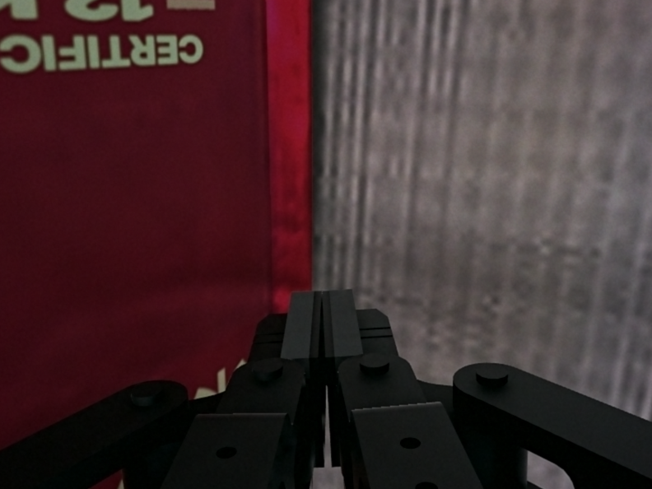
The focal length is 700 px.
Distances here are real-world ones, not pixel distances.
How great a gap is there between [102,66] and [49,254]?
35mm

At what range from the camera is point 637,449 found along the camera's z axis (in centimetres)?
8.9

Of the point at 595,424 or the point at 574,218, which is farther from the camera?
the point at 574,218

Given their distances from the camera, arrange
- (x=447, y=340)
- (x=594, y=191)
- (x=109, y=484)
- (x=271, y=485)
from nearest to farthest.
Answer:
1. (x=271, y=485)
2. (x=109, y=484)
3. (x=594, y=191)
4. (x=447, y=340)

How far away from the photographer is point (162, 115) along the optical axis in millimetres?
143

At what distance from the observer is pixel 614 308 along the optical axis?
0.181 meters

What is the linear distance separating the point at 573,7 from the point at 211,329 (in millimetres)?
116

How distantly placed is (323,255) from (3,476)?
0.131 meters

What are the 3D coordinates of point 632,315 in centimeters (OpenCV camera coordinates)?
(7.9, 1.8, 17.9)

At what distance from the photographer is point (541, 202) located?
0.595ft

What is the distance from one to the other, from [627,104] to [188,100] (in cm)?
10.3

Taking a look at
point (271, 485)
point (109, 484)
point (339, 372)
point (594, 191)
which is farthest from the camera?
point (594, 191)

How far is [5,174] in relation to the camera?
0.114 meters

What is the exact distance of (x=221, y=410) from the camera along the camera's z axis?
0.104 metres

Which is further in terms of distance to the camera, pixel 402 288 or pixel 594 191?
pixel 402 288

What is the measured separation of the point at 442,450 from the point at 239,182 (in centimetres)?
10.0

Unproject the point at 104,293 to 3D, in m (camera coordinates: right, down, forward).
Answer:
(-0.043, 0.009, 0.136)

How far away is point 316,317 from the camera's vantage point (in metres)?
0.139

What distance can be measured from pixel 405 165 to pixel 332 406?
89 mm

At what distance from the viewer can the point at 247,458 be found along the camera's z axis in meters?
0.083

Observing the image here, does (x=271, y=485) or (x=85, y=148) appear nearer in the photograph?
(x=271, y=485)

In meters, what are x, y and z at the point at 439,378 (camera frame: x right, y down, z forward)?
(0.034, 0.040, 0.207)

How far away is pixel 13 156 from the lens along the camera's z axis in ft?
0.377
